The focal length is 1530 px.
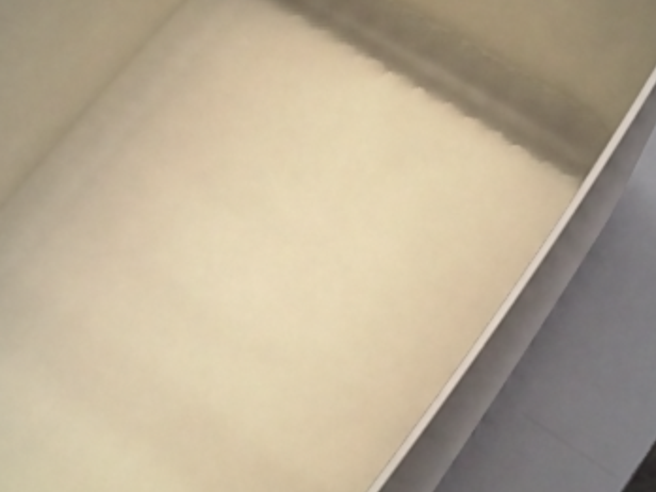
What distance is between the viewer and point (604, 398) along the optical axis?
0.489 meters

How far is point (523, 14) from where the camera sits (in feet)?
1.643

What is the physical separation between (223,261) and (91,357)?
0.053 metres

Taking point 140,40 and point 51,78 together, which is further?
point 140,40

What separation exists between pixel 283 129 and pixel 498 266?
8.9 centimetres

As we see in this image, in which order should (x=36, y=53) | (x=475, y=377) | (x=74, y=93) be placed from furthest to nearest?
(x=74, y=93) → (x=36, y=53) → (x=475, y=377)

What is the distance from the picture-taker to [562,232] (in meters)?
0.354

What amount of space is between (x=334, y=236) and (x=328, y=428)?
0.067 m

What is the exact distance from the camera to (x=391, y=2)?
53.8 centimetres

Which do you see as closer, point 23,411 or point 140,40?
point 23,411

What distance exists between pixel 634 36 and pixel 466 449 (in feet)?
0.456

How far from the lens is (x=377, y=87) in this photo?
53.3 centimetres

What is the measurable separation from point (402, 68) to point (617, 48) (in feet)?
0.278

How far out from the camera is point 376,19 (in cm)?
54.3

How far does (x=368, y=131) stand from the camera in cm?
52.5

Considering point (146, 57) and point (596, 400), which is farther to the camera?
point (146, 57)

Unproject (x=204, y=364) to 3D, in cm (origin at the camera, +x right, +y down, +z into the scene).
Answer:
(-3.9, 3.8, 48.7)

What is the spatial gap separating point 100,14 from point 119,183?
0.058 meters

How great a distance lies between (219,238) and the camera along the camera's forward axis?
50.7cm

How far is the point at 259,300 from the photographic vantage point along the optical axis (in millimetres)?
497

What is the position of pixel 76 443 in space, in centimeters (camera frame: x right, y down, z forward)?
(-7.8, 6.1, 47.6)

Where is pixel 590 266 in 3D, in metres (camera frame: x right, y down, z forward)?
(0.088, 0.007, 0.510)

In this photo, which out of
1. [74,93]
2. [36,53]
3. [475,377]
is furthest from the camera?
[74,93]
